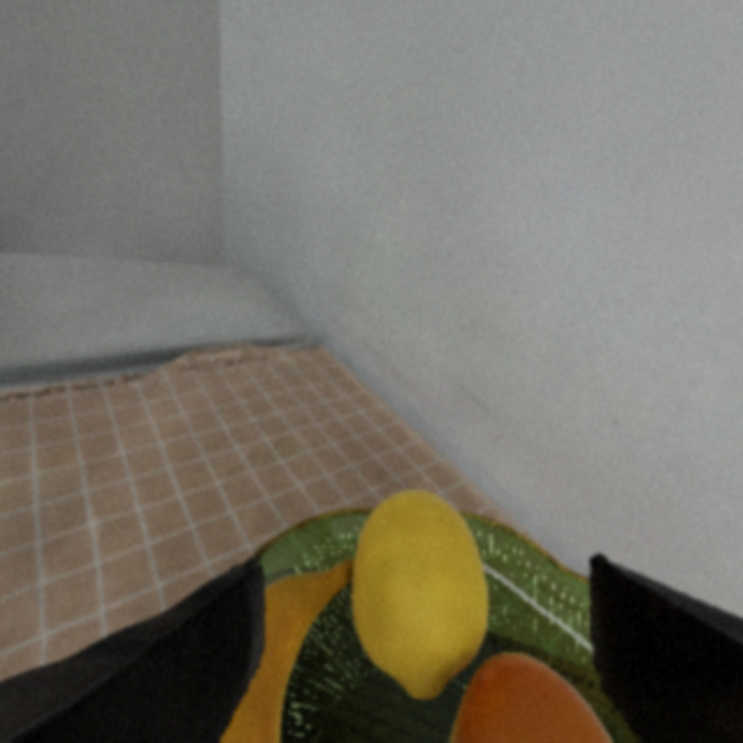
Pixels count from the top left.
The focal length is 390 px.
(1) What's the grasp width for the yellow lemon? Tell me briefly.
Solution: Around 6.0 cm across.
